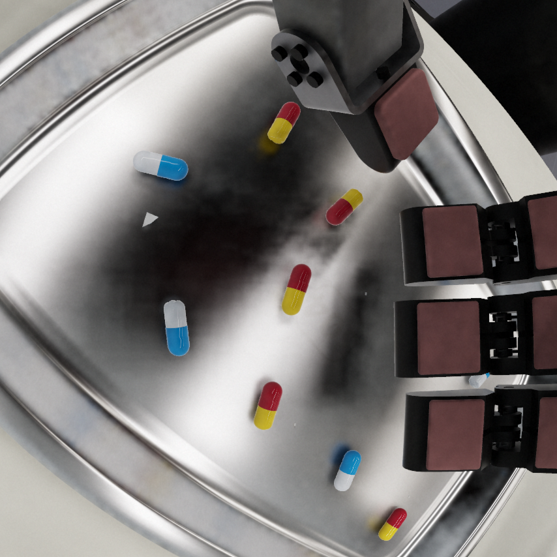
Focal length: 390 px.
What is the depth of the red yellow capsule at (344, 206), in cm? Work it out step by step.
True span ≈ 1.8 cm
Edges: (328, 222), (360, 192)
Span in the image = √((360 − 328)² + (222 − 192)²) = 44 px
Distance = focal length × true span ÷ span in the image = 390 × 1.8 ÷ 44 = 16.0 cm
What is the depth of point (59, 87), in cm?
10.0
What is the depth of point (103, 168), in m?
0.116
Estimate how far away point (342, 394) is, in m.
0.157
